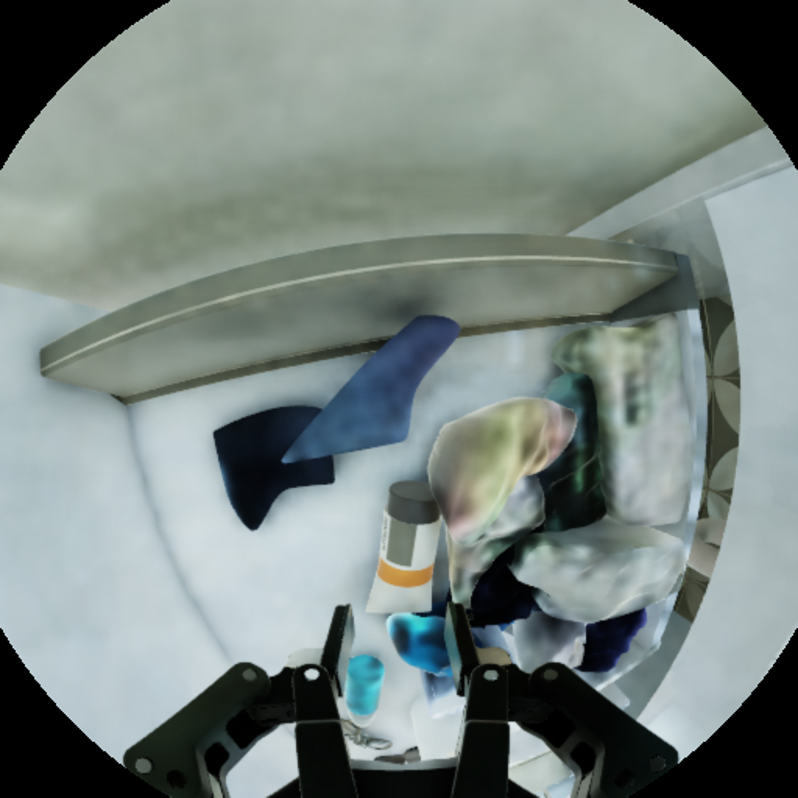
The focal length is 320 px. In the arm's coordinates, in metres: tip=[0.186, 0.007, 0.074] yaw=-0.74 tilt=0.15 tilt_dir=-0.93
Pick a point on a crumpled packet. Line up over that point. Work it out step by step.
Crumpled packet: pixel (582, 560)
Spot straight below the gripper: (390, 579)
Gap right in the image ≈ 0.090 m
Gap up in the image ≈ 0.016 m
Image right, in the arm's axes = (cos(yaw), sin(yaw)) = (cos(-0.74), sin(-0.74)) = (0.738, -0.674)
Image up, in the arm's axes = (-sin(yaw), cos(yaw)) = (0.674, 0.738)
Move = gap right · image right + gap up · image up = 0.090 · (0.738, -0.674) + 0.016 · (0.674, 0.738) = (0.077, -0.049) m
Goal = tip + move = (0.186, 0.007) + (0.077, -0.049) = (0.263, -0.042) m
Distance to move = √(0.077² + (-0.049)²) = 0.091 m
Lined up before the move (within 0.02 m)? 0.091 ≥ 0.02, so no
